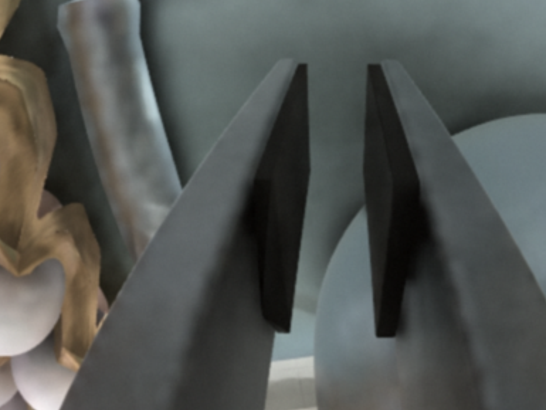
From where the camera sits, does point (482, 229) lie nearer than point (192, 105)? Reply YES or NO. YES
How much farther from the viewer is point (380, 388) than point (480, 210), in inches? 1.9
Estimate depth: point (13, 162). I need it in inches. 3.7
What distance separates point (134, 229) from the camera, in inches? 5.3
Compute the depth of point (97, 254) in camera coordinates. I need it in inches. 5.4
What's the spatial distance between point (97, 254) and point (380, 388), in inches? 4.3
